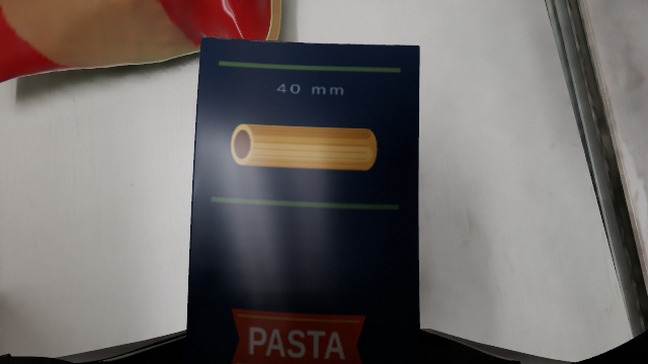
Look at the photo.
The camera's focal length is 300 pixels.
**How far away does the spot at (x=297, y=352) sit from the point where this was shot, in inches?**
3.5

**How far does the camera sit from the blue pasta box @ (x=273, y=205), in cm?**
9.3

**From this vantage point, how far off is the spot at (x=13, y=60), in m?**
0.199

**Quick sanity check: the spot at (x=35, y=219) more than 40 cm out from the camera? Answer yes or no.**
no

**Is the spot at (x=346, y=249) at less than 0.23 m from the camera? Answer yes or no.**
yes

